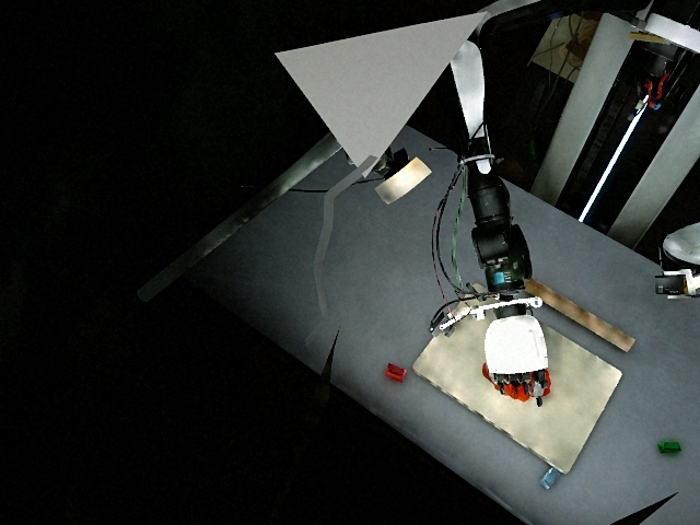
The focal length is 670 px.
Depth reading at the surface at (480,382)? Give it in centimeters. Roughly is fine. Answer: The surface at (480,382) is at a depth of 115cm.
Length of the straight line joining the wooden rolling pin at pixel (562,304) and the surface at (446,373)? Give it in centimeters. Roughly is fine. Answer: The vector from the wooden rolling pin at pixel (562,304) to the surface at (446,373) has a length of 26cm.
Give me the range from the camera to the wooden rolling pin at pixel (562,304). Give it in centimeters. Roughly is fine. Answer: The wooden rolling pin at pixel (562,304) is at a depth of 123cm.
the depth at the surface at (676,458)? Give it in centimeters. Roughly is fine. Answer: Relative to the camera, the surface at (676,458) sits at a depth of 110cm.
The surface at (574,515) is how far from the camera? Give it in centimeters. Roughly is fine. Answer: From where the picture was taken, the surface at (574,515) is about 104cm away.
From where this photo was taken, how far away is the surface at (606,494)? Give it in centimeters. Roughly is fine. Answer: The estimated depth of the surface at (606,494) from the camera is 106cm.
